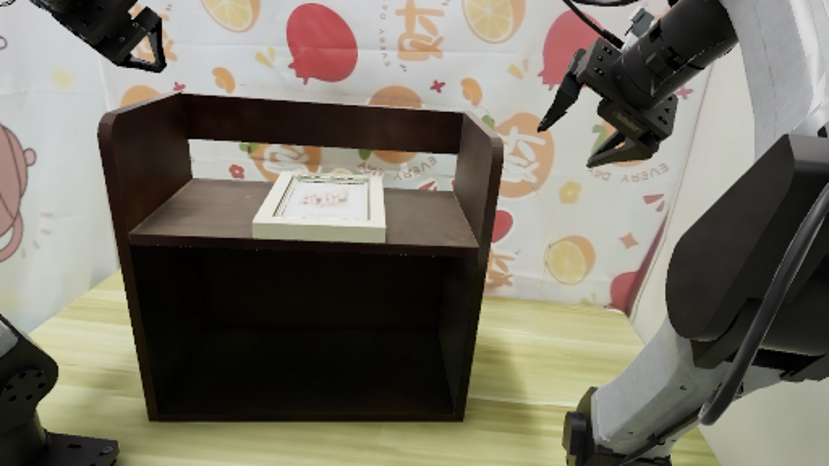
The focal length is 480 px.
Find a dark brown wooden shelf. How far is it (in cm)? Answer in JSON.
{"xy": [196, 347], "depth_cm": 72.4}
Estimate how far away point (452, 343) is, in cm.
67.6
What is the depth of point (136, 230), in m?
0.512
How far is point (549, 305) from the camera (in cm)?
94.6
